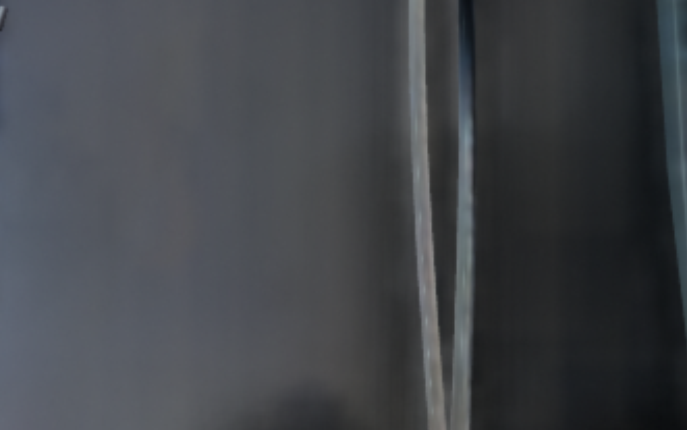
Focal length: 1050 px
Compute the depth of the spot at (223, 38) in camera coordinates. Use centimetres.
~11.0 centimetres
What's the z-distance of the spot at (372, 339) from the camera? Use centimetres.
~10.5 centimetres
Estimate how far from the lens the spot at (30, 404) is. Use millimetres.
~106 millimetres
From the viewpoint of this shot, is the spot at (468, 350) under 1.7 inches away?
no
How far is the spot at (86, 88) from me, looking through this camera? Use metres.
~0.110 metres
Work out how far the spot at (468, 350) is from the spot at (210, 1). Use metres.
~0.045 metres
